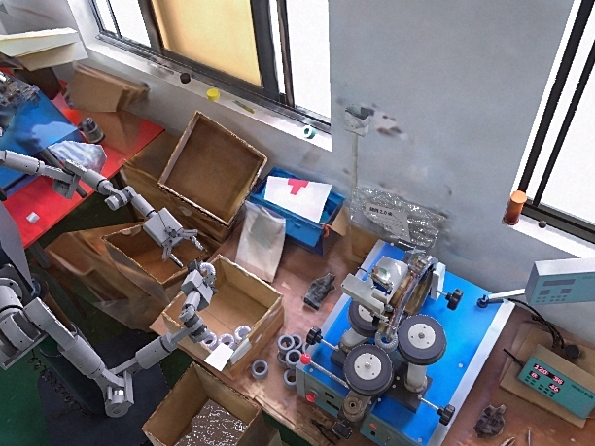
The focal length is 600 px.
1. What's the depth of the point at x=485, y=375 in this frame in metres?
2.09 m
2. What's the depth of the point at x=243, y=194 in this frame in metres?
2.46 m
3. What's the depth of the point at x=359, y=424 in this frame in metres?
1.78 m
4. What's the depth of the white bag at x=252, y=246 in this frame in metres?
2.37 m
